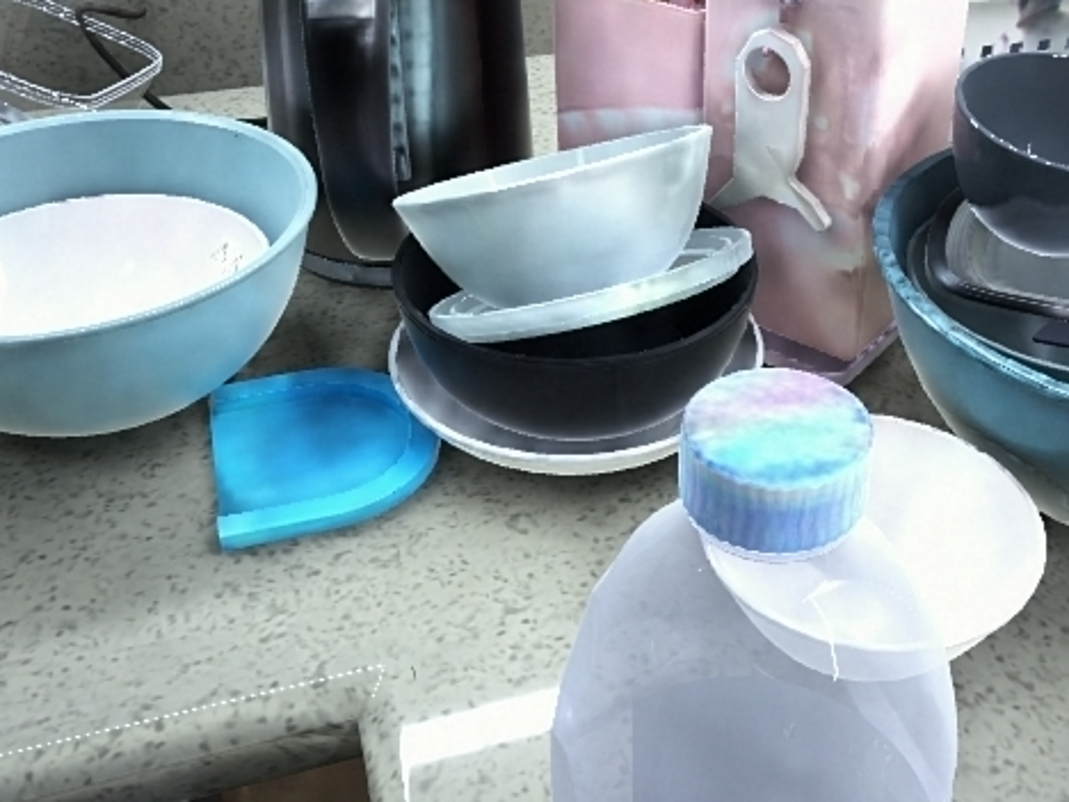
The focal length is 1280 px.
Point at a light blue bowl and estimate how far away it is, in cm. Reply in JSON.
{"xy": [133, 380], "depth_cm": 53.9}
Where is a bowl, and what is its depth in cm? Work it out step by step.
Pixel: (613, 197)
Edges: (429, 255), (703, 192)
Apparent size = sqrt((703 - 429)**2 + (255 - 192)**2) = 281 px
Real size ~ 12.4 cm
Depth = focal length * real size / apparent size = 1280 * 12.4 / 281 = 56.5 cm
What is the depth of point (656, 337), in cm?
65.3
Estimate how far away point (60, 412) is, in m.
0.539
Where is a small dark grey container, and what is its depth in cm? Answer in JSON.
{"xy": [1061, 135], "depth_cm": 62.0}
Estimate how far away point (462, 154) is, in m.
0.691
